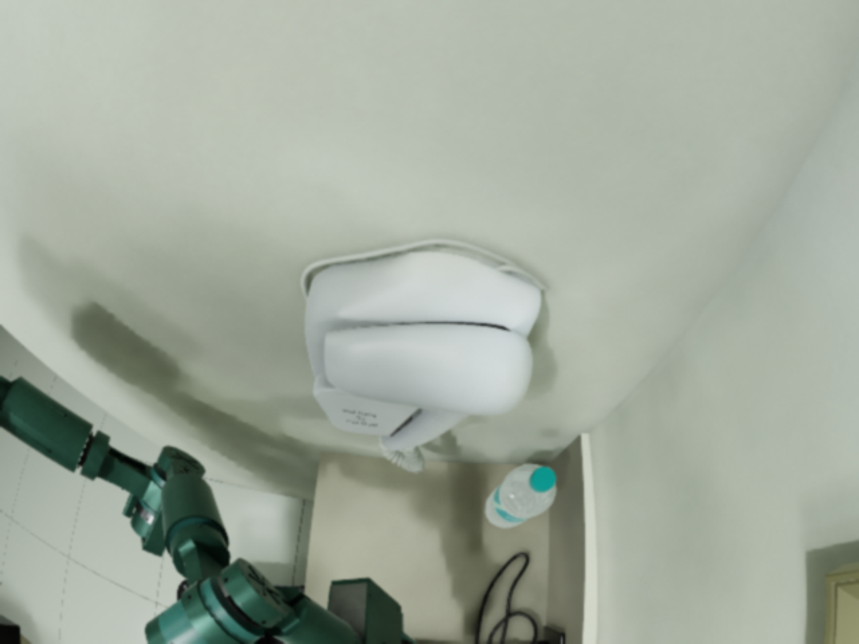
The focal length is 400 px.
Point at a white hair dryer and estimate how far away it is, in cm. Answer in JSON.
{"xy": [446, 380], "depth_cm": 25.7}
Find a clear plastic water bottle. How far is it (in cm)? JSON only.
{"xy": [503, 506], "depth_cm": 52.3}
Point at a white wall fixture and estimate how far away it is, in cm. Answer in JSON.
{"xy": [352, 297], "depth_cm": 26.9}
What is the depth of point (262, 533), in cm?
129.9
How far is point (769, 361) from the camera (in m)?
0.211
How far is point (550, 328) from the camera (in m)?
0.341
